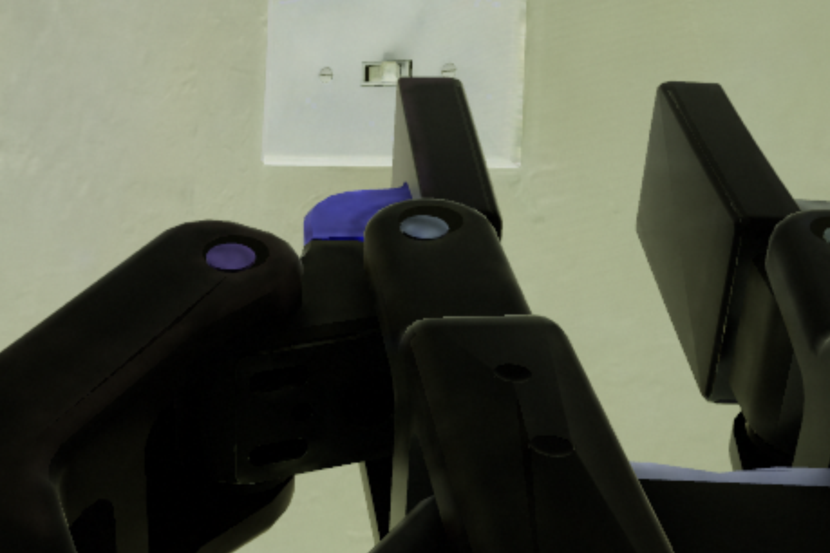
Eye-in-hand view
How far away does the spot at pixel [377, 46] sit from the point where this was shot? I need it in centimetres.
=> 59.5 cm
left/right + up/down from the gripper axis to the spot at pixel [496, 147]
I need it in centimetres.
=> 4.7 cm right, 16.5 cm down
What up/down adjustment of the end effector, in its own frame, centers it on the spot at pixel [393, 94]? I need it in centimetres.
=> 15.8 cm down
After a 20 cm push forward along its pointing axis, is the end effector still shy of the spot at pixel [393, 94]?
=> yes
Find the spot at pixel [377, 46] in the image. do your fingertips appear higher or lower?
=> lower
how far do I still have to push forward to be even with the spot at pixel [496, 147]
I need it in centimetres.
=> 35.3 cm
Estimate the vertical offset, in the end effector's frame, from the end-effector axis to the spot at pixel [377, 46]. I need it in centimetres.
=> 14.1 cm down
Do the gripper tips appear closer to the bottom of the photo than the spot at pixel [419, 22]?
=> yes
